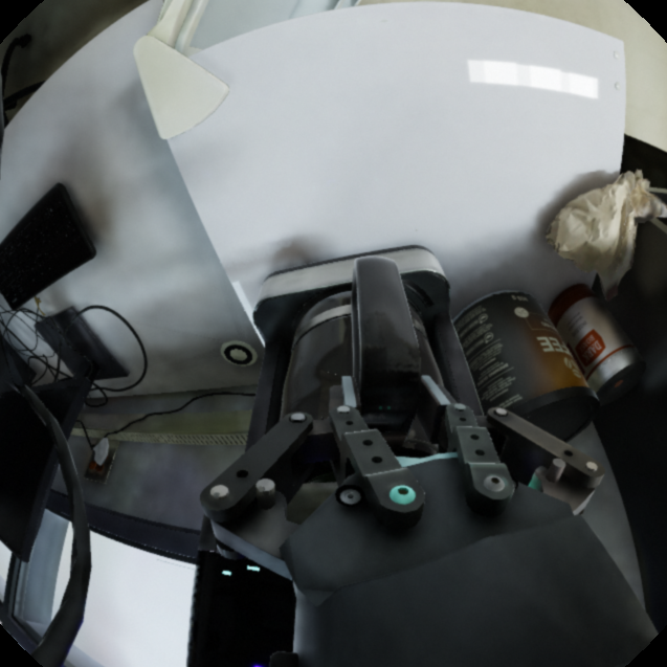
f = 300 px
1. How far is pixel 335,229 from where the picture was taken?
(1) 291mm
(2) 193mm
(3) 128mm
1
2. Is pixel 333,103 farther from the camera than the keyboard @ 38,254?
(1) No
(2) Yes
1
3. What distance is pixel 598,358 from the camera at?
(1) 254mm
(2) 134mm
1
4. Tell me the distance between the keyboard @ 38,254 and pixel 452,530.
(1) 1094mm
(2) 738mm
2
5. Tell me the distance from the viewpoint to pixel 155,449.
(1) 314mm
(2) 2739mm
(3) 647mm
(4) 1331mm
3
6. Compute the norm of the vector from pixel 598,358 to pixel 84,297.
(1) 506mm
(2) 288mm
(3) 888mm
(4) 164mm
3
7. What depth does the camera see pixel 84,297 at?
(1) 353mm
(2) 506mm
(3) 726mm
(4) 1041mm
2
